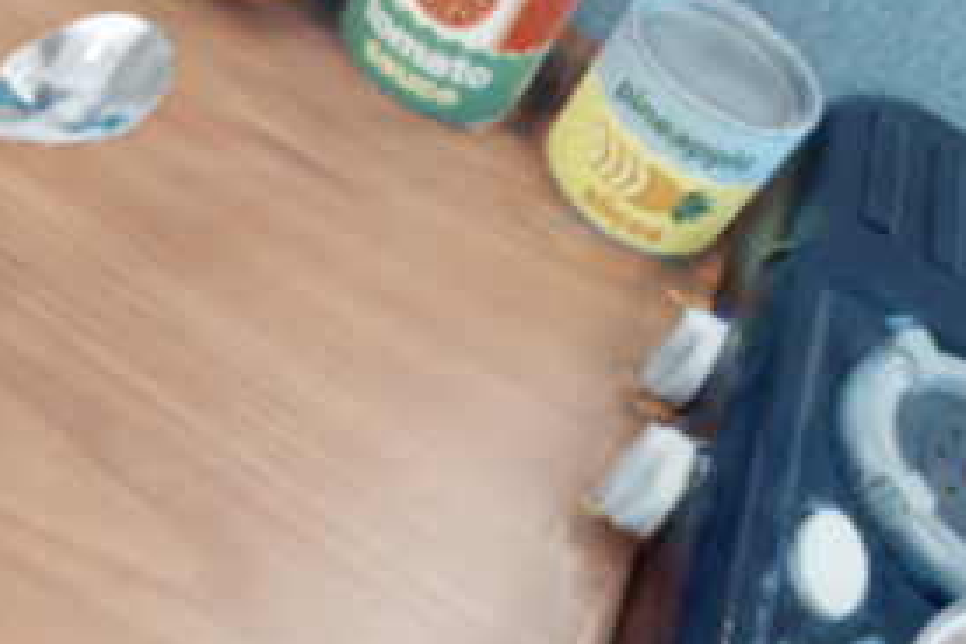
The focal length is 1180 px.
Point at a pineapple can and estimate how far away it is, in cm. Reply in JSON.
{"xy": [712, 82], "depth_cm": 35.7}
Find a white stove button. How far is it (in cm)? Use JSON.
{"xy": [827, 579], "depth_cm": 26.1}
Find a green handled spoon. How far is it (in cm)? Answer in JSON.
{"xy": [120, 78], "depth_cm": 26.6}
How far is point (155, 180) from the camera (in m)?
0.320
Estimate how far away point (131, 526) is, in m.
0.257
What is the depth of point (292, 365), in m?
0.300
